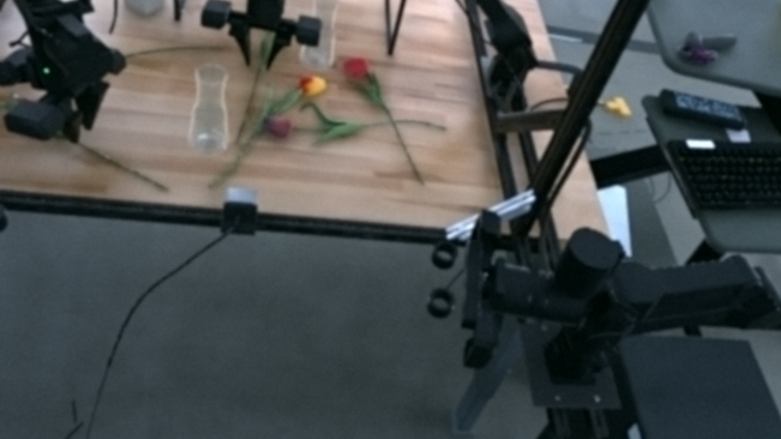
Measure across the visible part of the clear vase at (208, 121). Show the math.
Actual size ≈ 14.4 cm
Edge pixels: (208, 63), (208, 155)
Size in the image = 155 − 63 = 92 px
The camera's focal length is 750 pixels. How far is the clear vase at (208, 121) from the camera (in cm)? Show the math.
Distance = focal length × actual size ÷ size in the image = 750 × 14.4 ÷ 92 = 117.4 cm
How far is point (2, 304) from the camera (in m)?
1.74
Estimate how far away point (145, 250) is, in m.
1.94
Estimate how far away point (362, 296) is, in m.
2.02
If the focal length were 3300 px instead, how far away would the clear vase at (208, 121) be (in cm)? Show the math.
Distance = focal length × actual size ÷ size in the image = 3300 × 14.4 ÷ 92 = 516.5 cm
